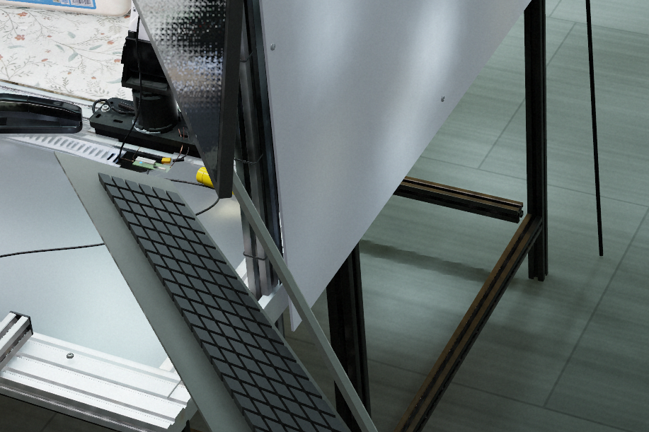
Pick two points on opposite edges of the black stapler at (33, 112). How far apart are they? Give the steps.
True span ≈ 5.6 cm
Opposite edges: (33, 96), (33, 133)
Span in pixels = 133 − 96 = 37 px
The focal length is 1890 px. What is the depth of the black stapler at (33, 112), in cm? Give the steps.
Depth = focal length × true span / span in pixels = 1890 × 5.6 / 37 = 286.1 cm
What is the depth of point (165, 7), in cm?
205.5
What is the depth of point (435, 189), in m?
3.604
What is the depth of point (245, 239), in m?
2.405
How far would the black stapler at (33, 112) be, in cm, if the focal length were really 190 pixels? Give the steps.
Depth = focal length × true span / span in pixels = 190 × 5.6 / 37 = 28.8 cm
